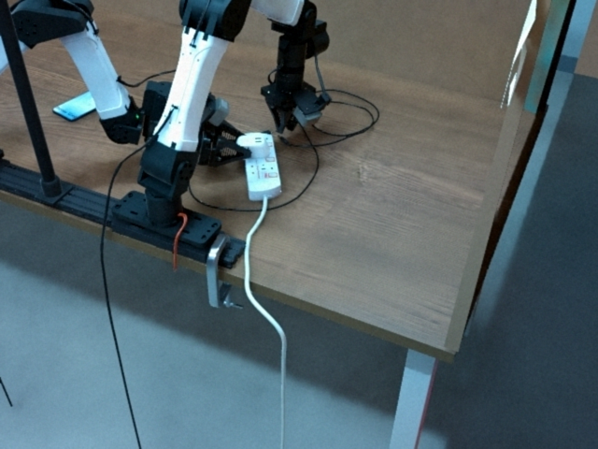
Prompt: How far is the phone located at (79,108) from where the picture was taken? Use m. Return JSON.
Response: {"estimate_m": 1.61}

Prompt: Less than 0.59 metres between the lens and the white socket strip located at (260,186)? Return JSON.
Response: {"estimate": false}

Prompt: Give the 3D distance separating the white socket strip located at (260,186) and the white charger plug located at (261,146). Use m. Return JSON.
Response: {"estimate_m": 0.10}

Prompt: If I'm looking through this camera, how far away is the white charger plug located at (261,146)? Use m. Return JSON.
Response: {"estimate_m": 1.42}

